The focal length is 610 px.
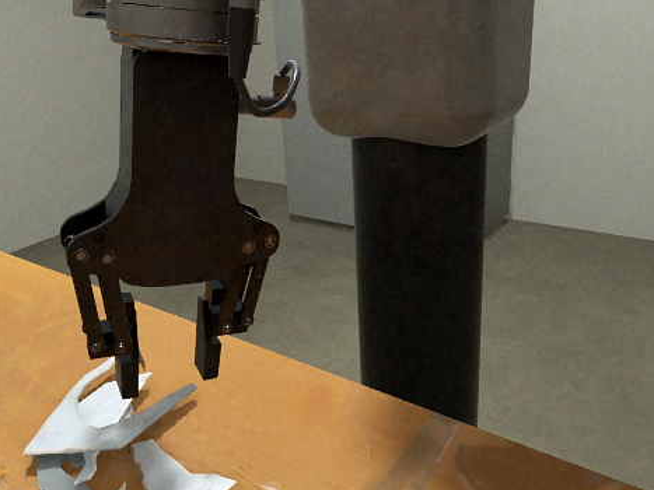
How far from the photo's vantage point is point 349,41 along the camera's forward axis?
1.666 feet

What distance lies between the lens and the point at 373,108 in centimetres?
51.8

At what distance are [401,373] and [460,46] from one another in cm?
32.6

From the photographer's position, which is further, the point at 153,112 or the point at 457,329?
the point at 457,329

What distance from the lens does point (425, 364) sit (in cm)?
61.7

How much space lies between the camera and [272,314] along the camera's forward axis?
6.869 ft

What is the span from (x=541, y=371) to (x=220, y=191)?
1649 mm

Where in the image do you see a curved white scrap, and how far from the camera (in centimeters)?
(70,434), 35.1 centimeters

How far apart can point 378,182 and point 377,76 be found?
101mm

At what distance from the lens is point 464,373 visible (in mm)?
636

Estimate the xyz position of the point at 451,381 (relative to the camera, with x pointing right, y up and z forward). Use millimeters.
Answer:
(125, -137, 630)

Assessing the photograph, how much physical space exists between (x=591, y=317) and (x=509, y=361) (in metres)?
0.393

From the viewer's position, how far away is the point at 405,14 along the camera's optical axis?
1.549ft

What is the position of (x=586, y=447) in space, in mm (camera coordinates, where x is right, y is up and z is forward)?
(588, -459, 1452)

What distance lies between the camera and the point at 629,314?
6.522ft

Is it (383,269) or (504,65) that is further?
(383,269)

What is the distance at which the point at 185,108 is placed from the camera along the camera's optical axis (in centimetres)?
22.7

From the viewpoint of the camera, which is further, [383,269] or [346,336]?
[346,336]
